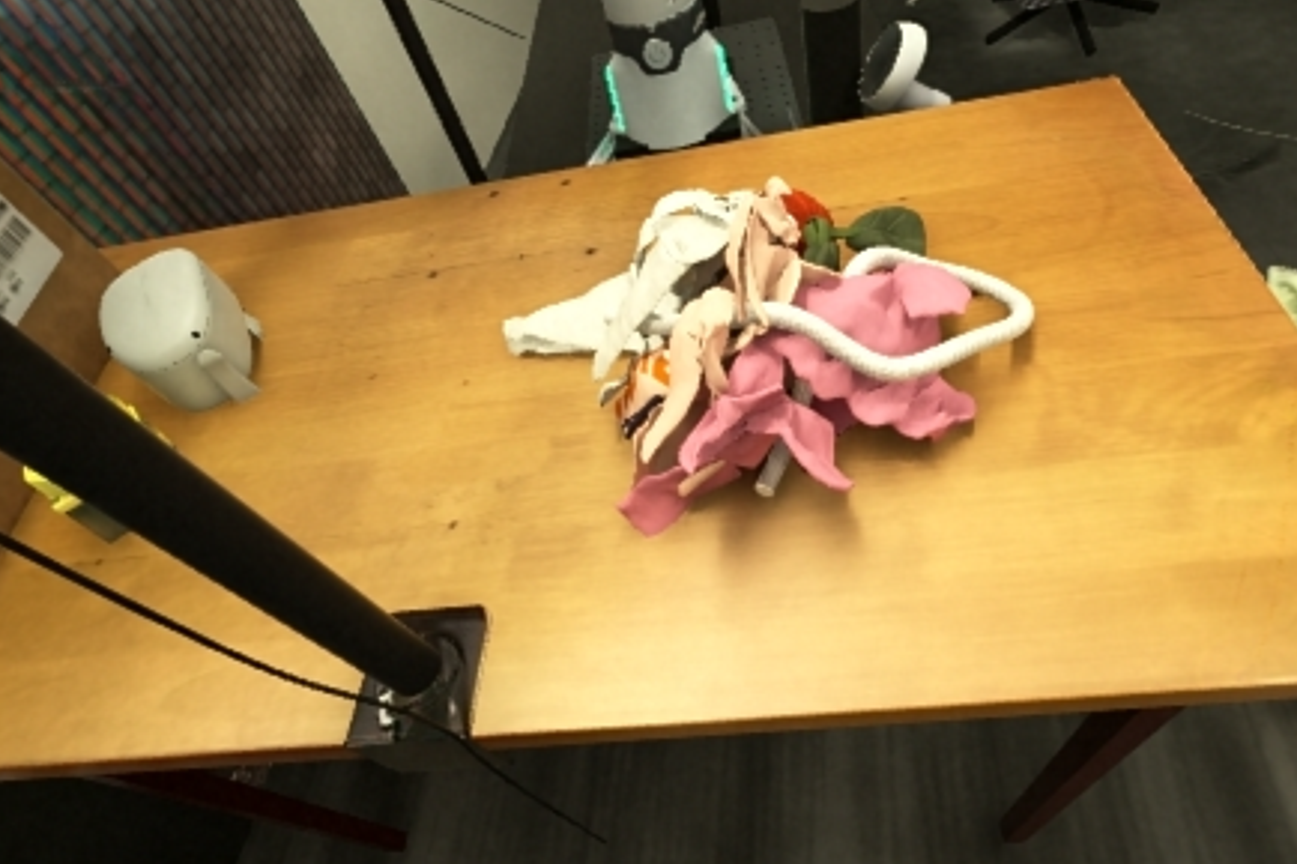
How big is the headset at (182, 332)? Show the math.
True span ≈ 16.4 cm
Edge pixels: (122, 272), (247, 397)
Span in pixels = √((247 − 122)² + (397 − 272)²) = 177 px
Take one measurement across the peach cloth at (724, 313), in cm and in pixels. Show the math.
True span ≈ 17.5 cm
Edge pixels: (623, 433), (796, 230)
Span in pixels = √((796 − 623)² + (433 − 230)²) = 267 px
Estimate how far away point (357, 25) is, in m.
1.87
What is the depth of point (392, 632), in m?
0.39
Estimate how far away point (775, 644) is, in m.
0.41
